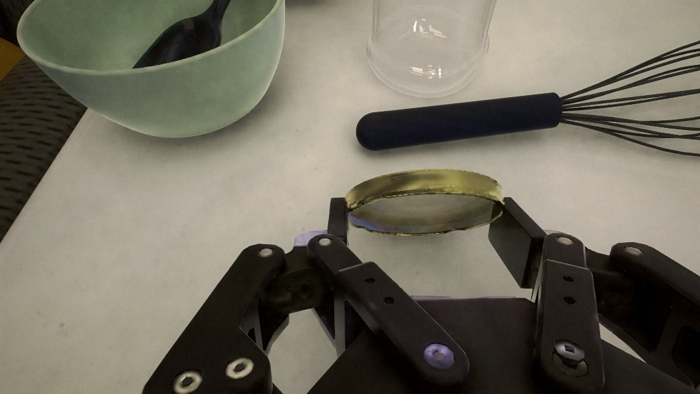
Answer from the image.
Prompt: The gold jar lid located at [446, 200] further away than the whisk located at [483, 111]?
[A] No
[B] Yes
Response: [A] No

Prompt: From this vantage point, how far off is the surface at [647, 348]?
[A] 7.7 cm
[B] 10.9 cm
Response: [B] 10.9 cm

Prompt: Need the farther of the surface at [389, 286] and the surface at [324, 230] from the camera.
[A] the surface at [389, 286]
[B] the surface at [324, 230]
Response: [B] the surface at [324, 230]

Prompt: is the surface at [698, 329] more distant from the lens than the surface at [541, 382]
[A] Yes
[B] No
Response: [A] Yes

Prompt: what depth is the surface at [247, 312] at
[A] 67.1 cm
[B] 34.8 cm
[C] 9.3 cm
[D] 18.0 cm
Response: [C] 9.3 cm

